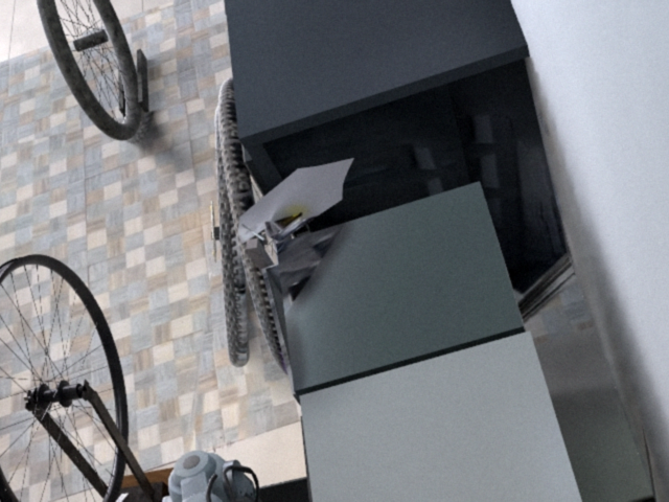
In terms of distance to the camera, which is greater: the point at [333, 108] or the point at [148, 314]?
point at [148, 314]
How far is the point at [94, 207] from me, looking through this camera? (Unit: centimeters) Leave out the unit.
325
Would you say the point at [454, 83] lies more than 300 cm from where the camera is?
no
